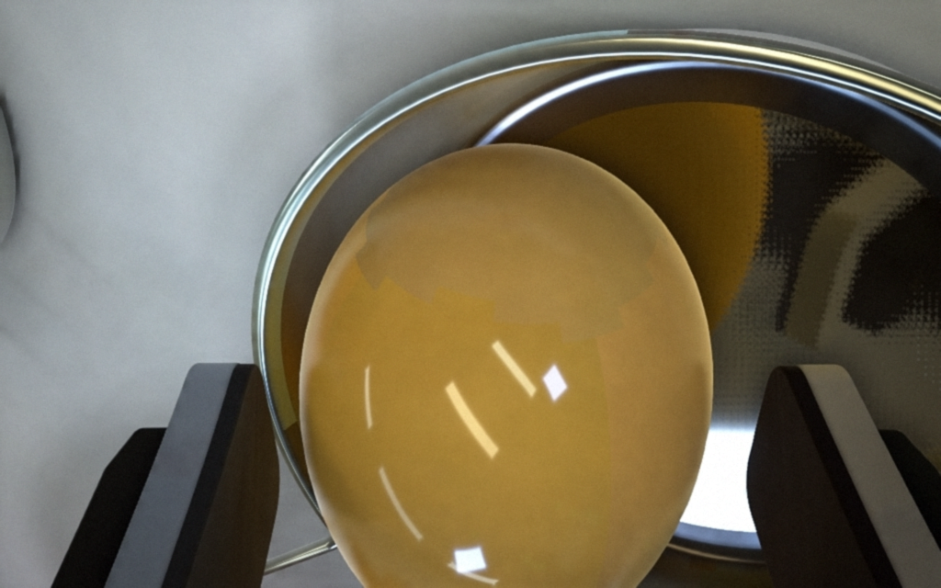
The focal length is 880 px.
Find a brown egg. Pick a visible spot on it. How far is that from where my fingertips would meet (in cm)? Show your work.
Where the fingertips would meet: pixel (511, 395), depth ≈ 10.2 cm
Brown egg: pixel (445, 460), depth ≈ 7.6 cm
Forward = object depth - fingertip depth = 7.6 - 10.2 = -2.6 cm
Right of the fingertips ≈ -0.7 cm
Down from the fingertips ≈ 0.3 cm
Total distance = √(forward² + right² + down²) = √((-2.6)² + (-0.7)² + 0.3²) = 2.7 cm
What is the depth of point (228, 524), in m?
0.08
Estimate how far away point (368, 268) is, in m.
0.08
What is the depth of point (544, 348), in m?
0.07
